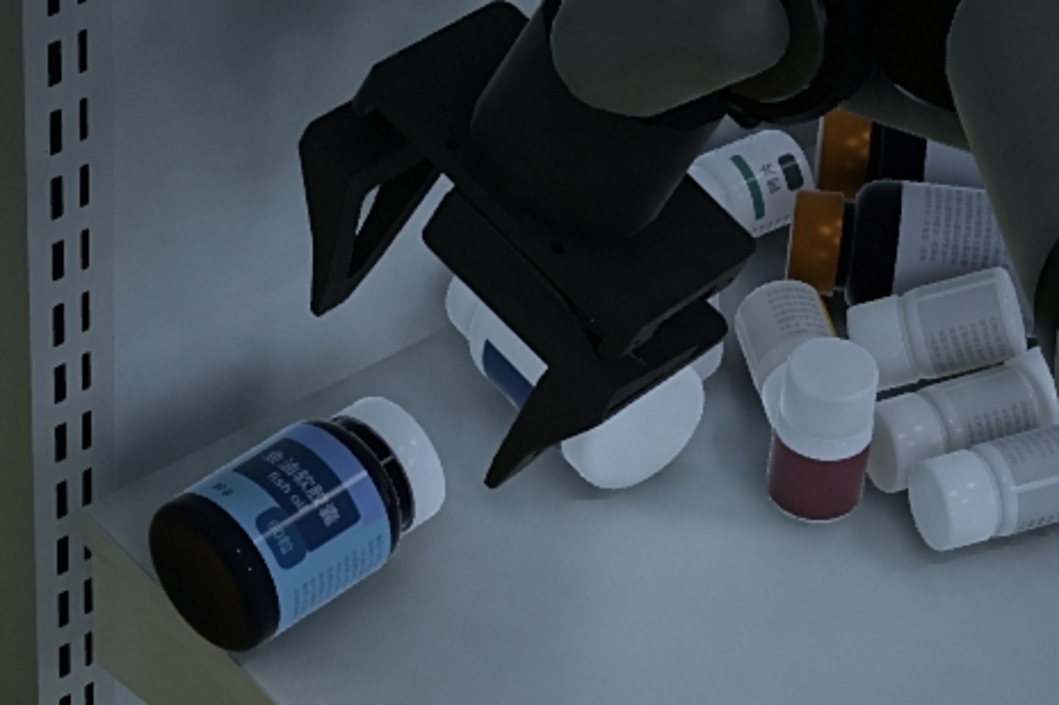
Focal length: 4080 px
the dark bottle @ (281,525) size along longest axis = 0.3 ft.
the small white bottle @ (966,304) camera distance = 4.3 ft.
depth of the white bottle @ (786,315) = 4.3 ft.
